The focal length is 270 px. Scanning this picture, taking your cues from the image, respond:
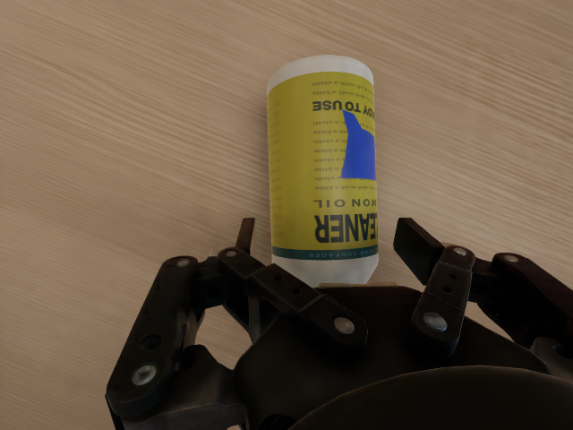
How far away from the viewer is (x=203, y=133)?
0.695 feet

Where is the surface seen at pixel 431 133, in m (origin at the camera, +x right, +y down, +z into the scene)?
(0.116, -0.065, 0.212)

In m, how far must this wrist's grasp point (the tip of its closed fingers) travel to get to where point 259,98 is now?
0.12

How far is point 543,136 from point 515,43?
0.253 ft

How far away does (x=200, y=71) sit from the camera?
21.1cm

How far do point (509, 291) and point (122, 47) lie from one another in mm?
295

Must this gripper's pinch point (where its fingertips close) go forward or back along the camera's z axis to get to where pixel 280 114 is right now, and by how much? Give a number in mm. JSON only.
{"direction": "back", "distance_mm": 18}

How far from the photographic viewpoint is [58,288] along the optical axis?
0.700ft

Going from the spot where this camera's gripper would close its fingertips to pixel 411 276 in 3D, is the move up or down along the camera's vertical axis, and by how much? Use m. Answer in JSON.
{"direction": "down", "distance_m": 0.044}

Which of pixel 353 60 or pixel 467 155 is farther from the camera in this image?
pixel 467 155

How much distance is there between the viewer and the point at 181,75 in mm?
211

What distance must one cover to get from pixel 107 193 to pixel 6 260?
0.10 meters

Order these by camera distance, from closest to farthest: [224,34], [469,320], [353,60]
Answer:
1. [469,320]
2. [353,60]
3. [224,34]

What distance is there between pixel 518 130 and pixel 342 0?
6.86 inches

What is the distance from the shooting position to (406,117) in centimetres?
21.2

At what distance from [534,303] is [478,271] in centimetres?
2.1

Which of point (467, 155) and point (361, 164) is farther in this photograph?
point (467, 155)

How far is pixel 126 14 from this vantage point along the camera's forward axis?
0.692 ft

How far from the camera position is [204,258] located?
0.21 m

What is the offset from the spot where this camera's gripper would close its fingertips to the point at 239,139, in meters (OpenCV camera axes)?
(-0.061, -0.066, 0.040)

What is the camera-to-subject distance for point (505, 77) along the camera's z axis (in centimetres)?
21.1

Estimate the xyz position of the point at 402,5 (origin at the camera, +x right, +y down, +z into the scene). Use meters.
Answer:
(0.092, -0.166, 0.211)

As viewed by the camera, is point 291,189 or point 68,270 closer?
point 291,189

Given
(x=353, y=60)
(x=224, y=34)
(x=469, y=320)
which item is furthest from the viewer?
(x=224, y=34)

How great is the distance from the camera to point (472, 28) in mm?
211

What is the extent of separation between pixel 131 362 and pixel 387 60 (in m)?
0.25

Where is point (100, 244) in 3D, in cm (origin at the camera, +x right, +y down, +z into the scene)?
(-14.9, 2.3, 21.3)
